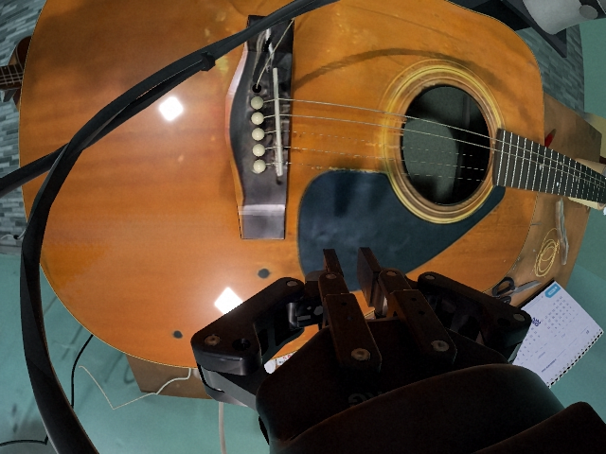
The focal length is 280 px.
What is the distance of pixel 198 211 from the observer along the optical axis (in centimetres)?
18.4

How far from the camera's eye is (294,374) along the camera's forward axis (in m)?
0.07

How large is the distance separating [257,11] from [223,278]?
19.6 cm

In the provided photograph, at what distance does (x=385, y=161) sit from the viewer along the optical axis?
0.643ft

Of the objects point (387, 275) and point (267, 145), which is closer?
point (387, 275)

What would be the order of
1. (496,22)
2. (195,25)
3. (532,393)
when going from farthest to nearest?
1. (496,22)
2. (195,25)
3. (532,393)

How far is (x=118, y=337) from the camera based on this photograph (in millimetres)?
202

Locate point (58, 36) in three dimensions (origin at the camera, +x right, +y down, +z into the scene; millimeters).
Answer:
(-194, -152, 121)

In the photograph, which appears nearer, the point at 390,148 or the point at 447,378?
the point at 447,378

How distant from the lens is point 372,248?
0.702ft

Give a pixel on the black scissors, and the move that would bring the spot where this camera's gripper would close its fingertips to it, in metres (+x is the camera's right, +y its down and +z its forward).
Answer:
(508, 290), offset (0.360, 0.097, 0.242)

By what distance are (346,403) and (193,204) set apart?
16.1cm

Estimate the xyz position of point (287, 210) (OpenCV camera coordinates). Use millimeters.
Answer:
(-11, -12, 195)

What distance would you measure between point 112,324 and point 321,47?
282 mm

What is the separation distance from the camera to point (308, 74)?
17.0cm

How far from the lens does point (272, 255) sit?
0.20 m

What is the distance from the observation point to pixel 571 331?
35.1 centimetres

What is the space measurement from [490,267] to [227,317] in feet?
0.89
